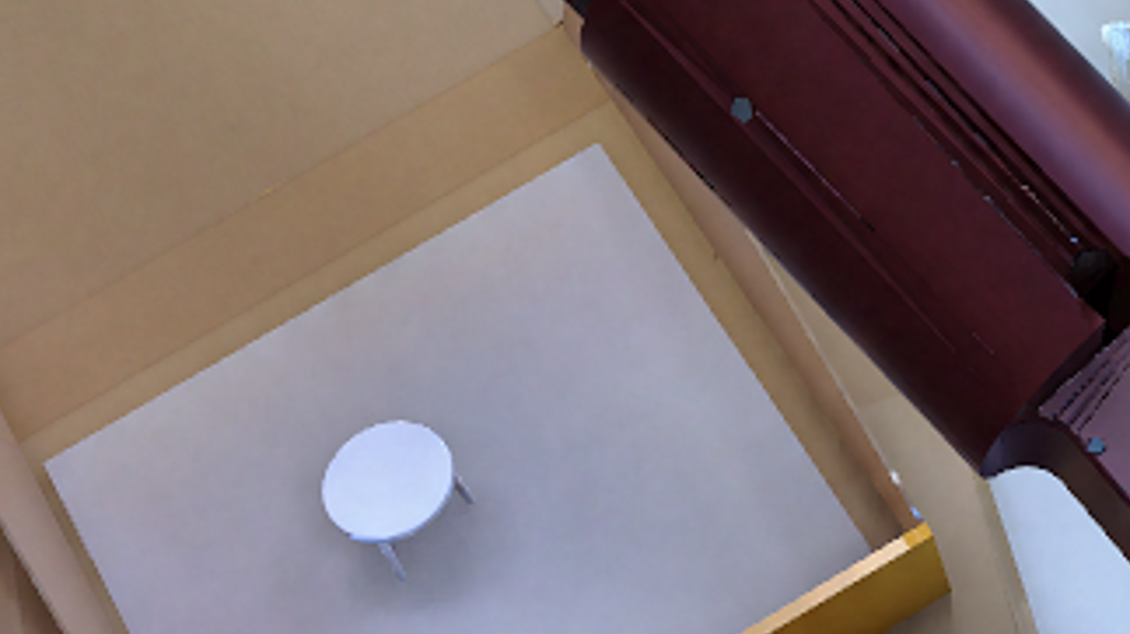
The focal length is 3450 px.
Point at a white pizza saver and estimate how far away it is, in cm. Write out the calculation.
Position in the image: (376, 467)
Edges: (353, 536), (438, 437)
Size in pixels = sqrt((438 - 353)^2 + (536 - 437)^2) = 130 px
True size: about 4.3 cm
Distance = focal length * true size / size in pixels = 3450 * 4.3 / 130 = 114.1 cm
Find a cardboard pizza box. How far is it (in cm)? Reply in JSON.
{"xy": [239, 155], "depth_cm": 124.7}
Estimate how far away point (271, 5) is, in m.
1.281
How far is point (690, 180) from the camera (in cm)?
118.0
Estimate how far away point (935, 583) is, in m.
1.092
